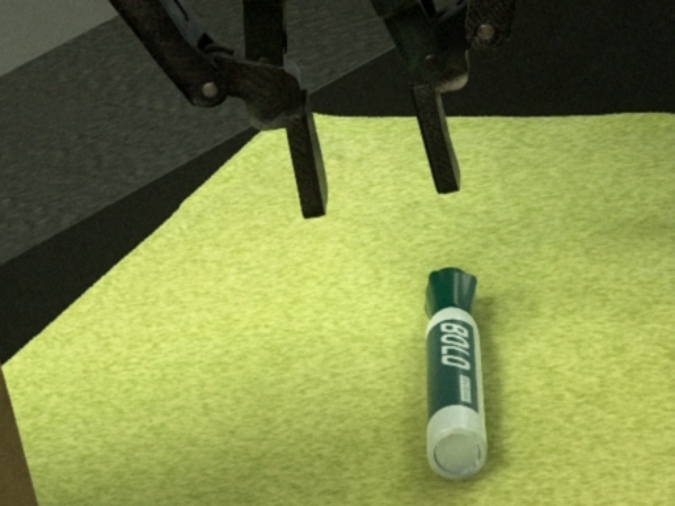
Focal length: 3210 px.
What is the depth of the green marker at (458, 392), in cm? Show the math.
Actual size ≈ 1.7 cm
Opposite edges: (426, 393), (482, 392)
Size in pixels = √((482 − 426)² + (393 − 392)²) = 56 px
Distance from the camera = focal length × actual size ÷ size in pixels = 3210 × 1.7 ÷ 56 = 97.4 cm
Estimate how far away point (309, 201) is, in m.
0.983
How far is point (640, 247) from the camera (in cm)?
109.5
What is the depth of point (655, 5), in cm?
131.1
